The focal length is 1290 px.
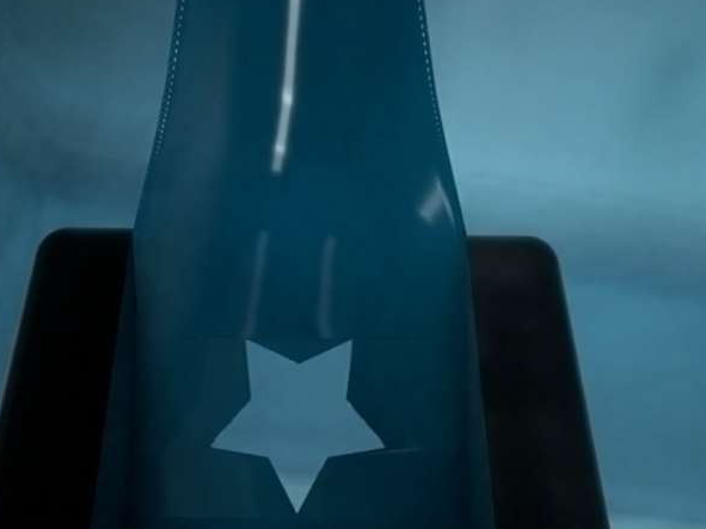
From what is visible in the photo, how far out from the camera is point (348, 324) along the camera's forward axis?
9.4 centimetres

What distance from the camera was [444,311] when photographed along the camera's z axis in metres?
0.092

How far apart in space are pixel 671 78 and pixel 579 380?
0.133 meters

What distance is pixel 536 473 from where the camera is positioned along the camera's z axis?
77mm

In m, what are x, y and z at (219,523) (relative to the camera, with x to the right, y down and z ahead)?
(-0.009, 0.018, 0.090)

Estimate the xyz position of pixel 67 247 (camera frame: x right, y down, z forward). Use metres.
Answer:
(-0.020, -0.001, 0.089)

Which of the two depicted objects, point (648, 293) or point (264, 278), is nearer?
point (264, 278)

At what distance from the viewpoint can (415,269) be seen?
0.093m

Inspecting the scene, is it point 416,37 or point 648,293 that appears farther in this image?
point 648,293

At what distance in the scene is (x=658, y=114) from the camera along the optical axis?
0.693ft

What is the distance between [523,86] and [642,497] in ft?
0.219

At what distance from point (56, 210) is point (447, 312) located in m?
0.130

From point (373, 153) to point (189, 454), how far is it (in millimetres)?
25

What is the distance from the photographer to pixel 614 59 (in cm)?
20.3

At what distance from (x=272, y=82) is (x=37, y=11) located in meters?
0.114

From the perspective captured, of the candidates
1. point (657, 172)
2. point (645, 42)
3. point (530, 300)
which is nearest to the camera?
point (530, 300)

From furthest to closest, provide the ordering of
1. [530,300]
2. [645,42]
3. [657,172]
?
[657,172] > [645,42] > [530,300]

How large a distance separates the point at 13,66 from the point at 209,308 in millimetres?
123

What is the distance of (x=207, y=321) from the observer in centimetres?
9.3

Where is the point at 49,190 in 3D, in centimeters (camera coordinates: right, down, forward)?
(-5.0, -1.2, 21.1)

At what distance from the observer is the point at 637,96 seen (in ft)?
0.684

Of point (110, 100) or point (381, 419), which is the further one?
point (110, 100)

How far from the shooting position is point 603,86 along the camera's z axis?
207 millimetres
